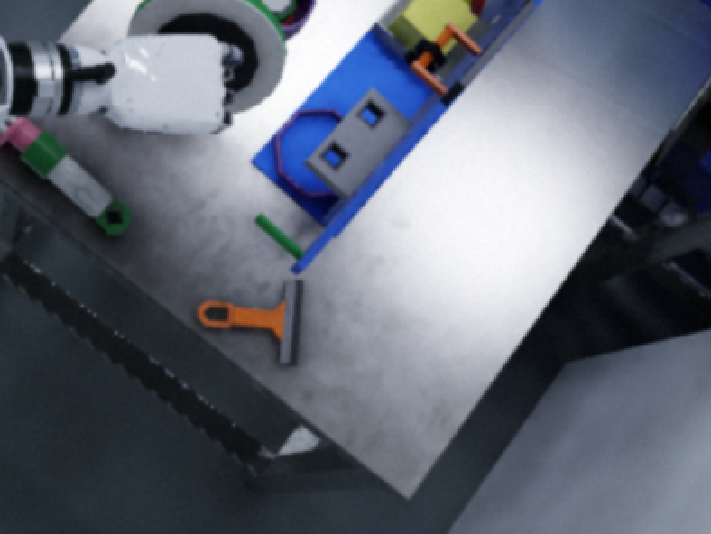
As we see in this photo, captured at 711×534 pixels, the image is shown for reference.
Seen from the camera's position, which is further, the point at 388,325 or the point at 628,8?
the point at 628,8

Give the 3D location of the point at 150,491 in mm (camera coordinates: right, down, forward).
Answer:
(-281, 308, 2200)

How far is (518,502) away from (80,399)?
61.1cm

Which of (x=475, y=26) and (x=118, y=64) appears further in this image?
(x=475, y=26)

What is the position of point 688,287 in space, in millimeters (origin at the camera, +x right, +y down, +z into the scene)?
(450, 28, 2175)

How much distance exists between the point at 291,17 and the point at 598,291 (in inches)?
39.08

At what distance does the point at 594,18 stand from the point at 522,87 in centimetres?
11.0

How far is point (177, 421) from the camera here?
2.222 metres

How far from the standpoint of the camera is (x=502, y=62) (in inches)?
63.09

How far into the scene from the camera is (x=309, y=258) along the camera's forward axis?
1329mm

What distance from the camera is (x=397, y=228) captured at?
1553mm

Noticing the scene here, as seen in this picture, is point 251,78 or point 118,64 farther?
point 251,78

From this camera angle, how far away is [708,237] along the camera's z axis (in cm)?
184.8

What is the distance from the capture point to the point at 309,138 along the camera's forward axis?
1539 millimetres

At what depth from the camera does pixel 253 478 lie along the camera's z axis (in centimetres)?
212.3

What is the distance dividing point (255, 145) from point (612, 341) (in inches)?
39.61

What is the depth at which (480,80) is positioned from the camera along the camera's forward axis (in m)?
1.594
